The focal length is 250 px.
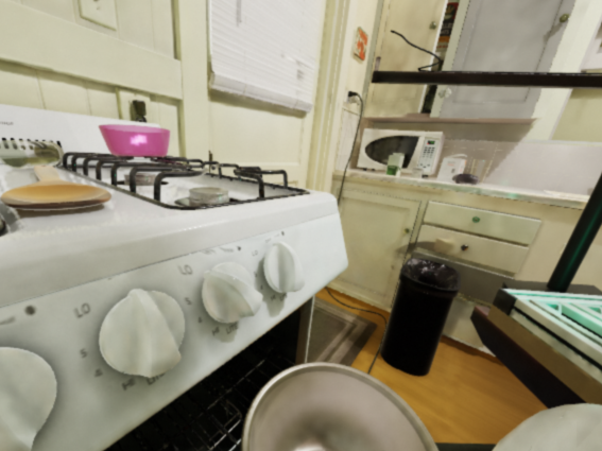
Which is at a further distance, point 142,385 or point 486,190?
point 486,190

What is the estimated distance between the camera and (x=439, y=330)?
3.871 ft

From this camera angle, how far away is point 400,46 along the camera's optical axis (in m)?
1.57

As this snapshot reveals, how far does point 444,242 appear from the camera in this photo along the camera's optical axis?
1424 mm

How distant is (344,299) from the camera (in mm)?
1824

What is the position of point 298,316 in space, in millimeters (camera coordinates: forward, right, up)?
(444, -8, -169)

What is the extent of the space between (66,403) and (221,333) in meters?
0.10

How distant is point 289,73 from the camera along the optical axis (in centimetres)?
126.8

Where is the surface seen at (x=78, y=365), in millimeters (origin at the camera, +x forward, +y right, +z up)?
(129, -128, -81)

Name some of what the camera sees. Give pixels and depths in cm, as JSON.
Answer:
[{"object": "waste bin", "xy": [416, 350], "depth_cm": 120.2}, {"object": "wooden spoon", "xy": [55, 197], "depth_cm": 21.0}]

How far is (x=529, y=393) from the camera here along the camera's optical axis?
123.3 cm

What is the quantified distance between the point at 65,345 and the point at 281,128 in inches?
53.68

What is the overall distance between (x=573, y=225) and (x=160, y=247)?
1.59m

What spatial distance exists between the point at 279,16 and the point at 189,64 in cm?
60.7

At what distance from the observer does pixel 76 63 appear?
54.4cm

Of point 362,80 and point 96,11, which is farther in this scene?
point 362,80

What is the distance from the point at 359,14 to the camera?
1.52 meters

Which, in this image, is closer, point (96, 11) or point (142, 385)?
point (142, 385)
